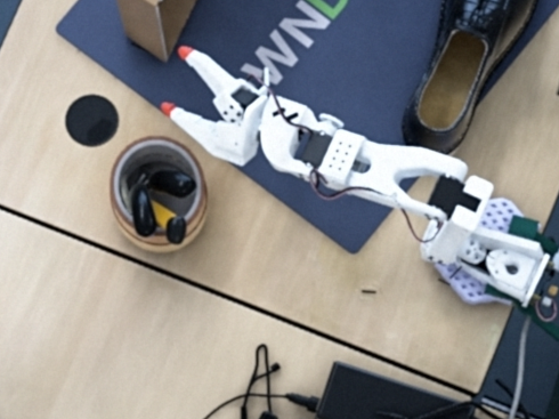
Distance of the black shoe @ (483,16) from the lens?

The black shoe @ (483,16) sits about 10.0 ft away.

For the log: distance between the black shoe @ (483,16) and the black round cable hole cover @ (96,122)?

My estimate is 1.3 ft.

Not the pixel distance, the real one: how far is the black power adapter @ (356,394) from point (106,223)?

Estimated: 1.0 ft.

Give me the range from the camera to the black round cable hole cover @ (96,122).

10.2 ft.

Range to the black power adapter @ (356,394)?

9.9 ft or so.

